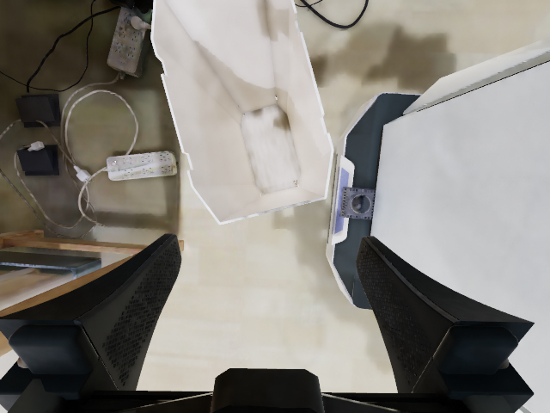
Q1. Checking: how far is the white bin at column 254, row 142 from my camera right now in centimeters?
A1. 76.2

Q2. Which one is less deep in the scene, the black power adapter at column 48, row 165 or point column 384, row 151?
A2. point column 384, row 151

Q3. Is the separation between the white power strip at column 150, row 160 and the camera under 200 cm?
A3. Yes.

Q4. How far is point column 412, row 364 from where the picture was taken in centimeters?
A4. 9.1

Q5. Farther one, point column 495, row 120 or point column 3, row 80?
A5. point column 3, row 80

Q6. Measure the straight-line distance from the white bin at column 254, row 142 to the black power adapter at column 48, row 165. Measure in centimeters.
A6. 66.5

